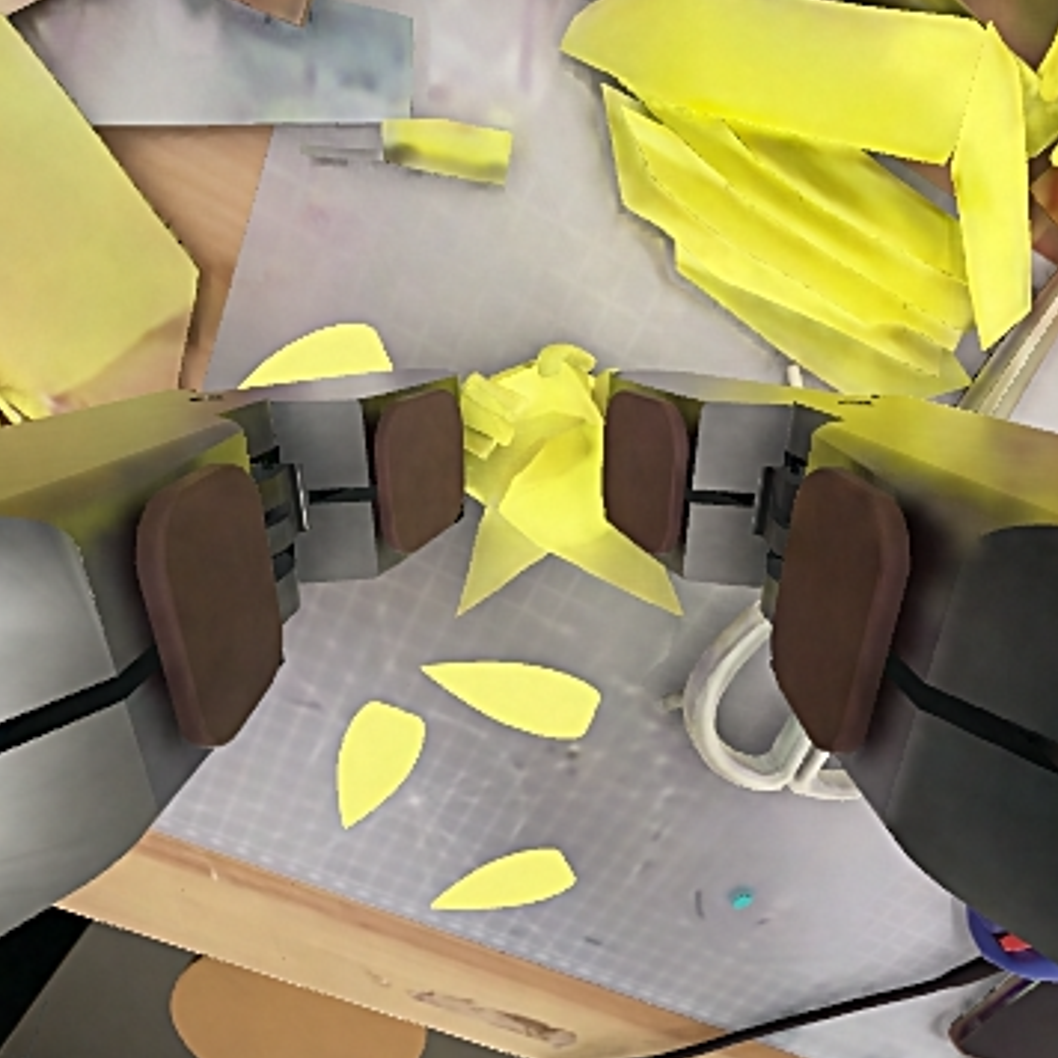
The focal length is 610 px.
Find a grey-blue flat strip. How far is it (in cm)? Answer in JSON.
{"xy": [105, 19], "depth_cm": 13.2}
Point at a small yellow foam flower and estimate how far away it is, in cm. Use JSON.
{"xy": [554, 471], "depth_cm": 13.6}
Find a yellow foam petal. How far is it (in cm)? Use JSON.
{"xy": [527, 696], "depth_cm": 20.4}
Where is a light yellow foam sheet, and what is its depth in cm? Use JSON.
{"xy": [10, 248], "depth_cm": 14.6}
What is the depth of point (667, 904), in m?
0.24
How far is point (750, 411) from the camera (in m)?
0.10
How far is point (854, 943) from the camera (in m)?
0.25
